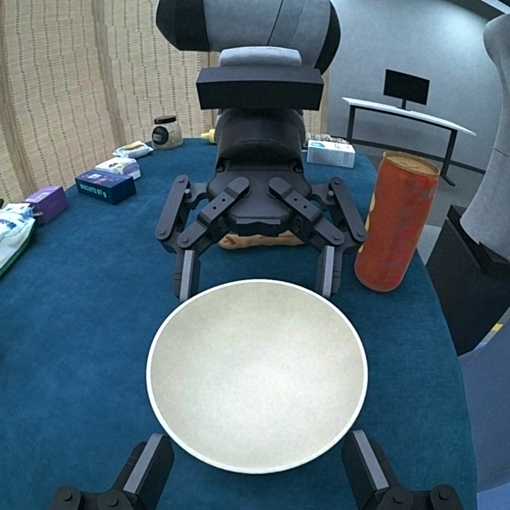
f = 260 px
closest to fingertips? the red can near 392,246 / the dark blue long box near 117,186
Of the red can near 392,246 and the dark blue long box near 117,186, the one closer to the gripper's fingertips is the red can.
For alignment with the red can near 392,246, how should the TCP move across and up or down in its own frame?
In the end effector's frame, pointing the fingers straight at the red can near 392,246 calls for a shift of 126 mm right and 77 mm up.
